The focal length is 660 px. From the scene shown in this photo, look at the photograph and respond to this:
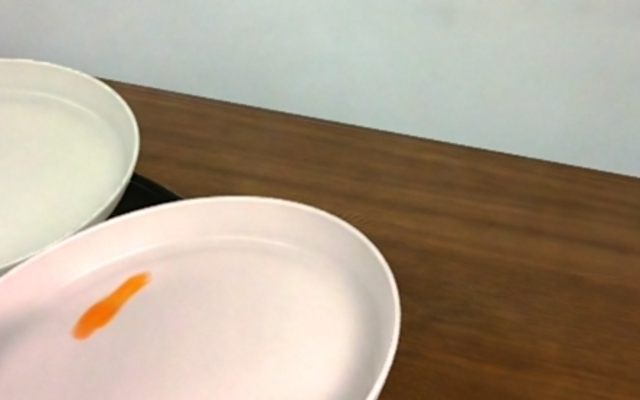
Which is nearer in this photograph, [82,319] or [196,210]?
[82,319]

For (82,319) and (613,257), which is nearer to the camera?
(82,319)

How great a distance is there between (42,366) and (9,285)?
46 mm

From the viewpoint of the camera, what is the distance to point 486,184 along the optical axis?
45.8 centimetres

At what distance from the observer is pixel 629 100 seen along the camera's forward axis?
18.21 inches

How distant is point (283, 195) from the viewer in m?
0.42

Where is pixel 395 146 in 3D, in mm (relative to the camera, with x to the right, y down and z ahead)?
(57, -40, 498)

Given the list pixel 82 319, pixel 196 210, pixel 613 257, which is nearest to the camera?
pixel 82 319

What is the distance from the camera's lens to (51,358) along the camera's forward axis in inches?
10.74

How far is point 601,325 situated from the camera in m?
0.34

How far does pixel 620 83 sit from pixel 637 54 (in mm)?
22

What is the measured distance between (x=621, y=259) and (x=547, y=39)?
162 millimetres

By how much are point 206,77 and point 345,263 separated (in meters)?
0.30

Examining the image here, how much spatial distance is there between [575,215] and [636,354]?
130 millimetres

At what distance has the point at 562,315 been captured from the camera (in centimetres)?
34.0

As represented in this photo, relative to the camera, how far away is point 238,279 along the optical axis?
0.984 feet

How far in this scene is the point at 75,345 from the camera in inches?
10.93

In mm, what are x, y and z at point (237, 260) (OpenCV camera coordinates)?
(-39, 29, 313)

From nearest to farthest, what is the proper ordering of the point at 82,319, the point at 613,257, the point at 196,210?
the point at 82,319, the point at 196,210, the point at 613,257

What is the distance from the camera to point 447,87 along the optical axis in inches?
19.36

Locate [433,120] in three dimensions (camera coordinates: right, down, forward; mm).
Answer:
(87, -61, 507)

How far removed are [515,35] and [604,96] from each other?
7.7 centimetres
